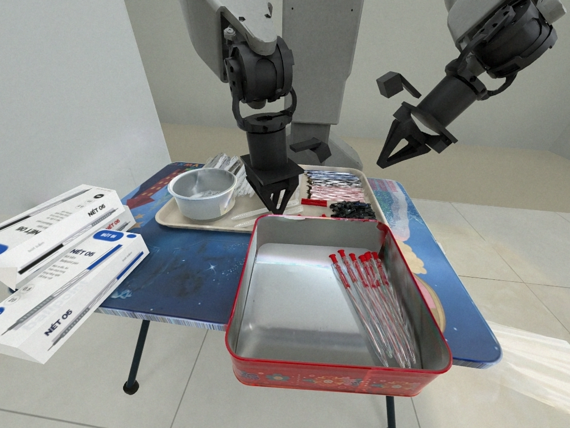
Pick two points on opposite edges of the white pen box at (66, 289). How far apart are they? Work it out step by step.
Physical span ~ 7.6 cm
Endpoints: (45, 269), (91, 313)
Apparent span = sqrt((91 - 45)**2 + (313 - 269)**2) = 64 px
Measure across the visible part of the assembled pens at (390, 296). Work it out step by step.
Physical span ~ 14.5 cm
Endpoints: (374, 252), (415, 363)
Apparent span = sqrt((415 - 374)**2 + (363 - 252)**2) = 118 px
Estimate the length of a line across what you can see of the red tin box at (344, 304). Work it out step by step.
Physical span ~ 19.5 cm
Endpoints: (234, 297), (431, 311)
Apparent span = sqrt((431 - 234)**2 + (311 - 297)**2) = 197 px
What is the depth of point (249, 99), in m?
0.26
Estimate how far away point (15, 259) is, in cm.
23.9
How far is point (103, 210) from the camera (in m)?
0.32
